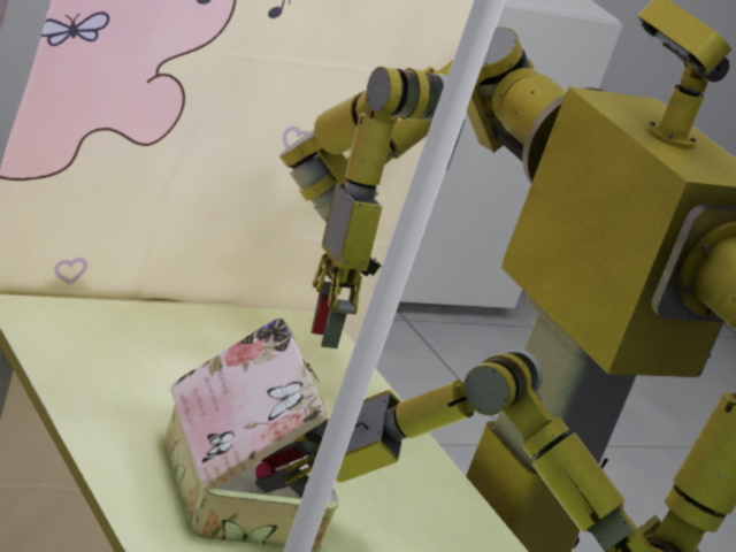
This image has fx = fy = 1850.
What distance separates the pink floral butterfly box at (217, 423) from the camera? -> Approximately 238 centimeters.
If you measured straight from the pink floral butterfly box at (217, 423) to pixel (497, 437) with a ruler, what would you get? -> Approximately 51 centimeters.
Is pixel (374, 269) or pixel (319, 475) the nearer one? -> Pixel (319, 475).
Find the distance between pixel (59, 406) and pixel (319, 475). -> Approximately 86 centimeters.
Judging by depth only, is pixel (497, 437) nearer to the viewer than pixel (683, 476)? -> No.
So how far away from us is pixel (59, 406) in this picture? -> Approximately 253 centimeters.
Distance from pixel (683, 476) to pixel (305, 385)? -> Approximately 49 centimeters.
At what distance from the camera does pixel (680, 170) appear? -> Approximately 241 centimeters.
